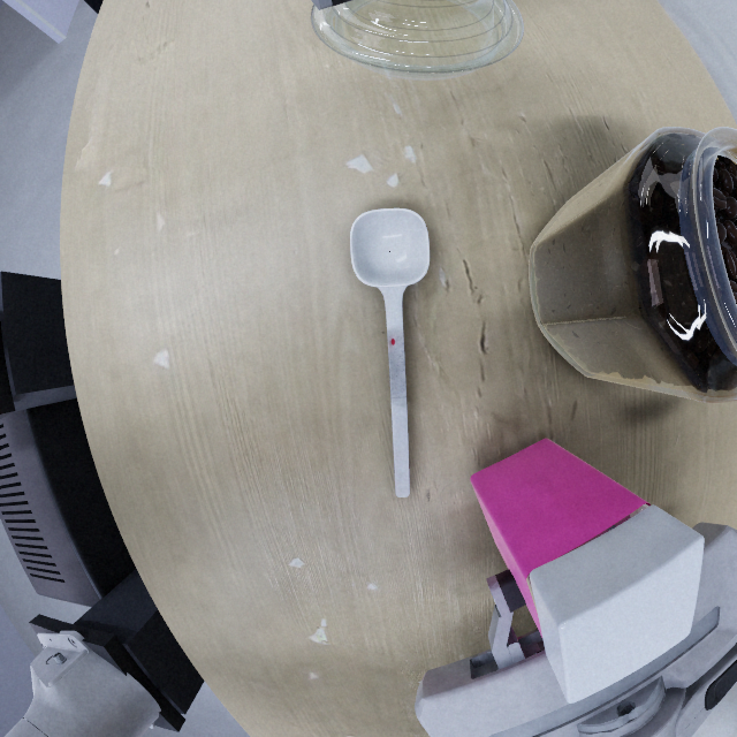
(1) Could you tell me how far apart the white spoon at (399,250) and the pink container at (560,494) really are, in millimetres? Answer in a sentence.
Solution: The distance is about 158 millimetres.
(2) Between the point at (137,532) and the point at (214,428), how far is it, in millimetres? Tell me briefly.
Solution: Around 135 millimetres, point to point.
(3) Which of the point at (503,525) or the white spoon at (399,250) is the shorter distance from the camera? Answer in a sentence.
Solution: The point at (503,525) is in front.
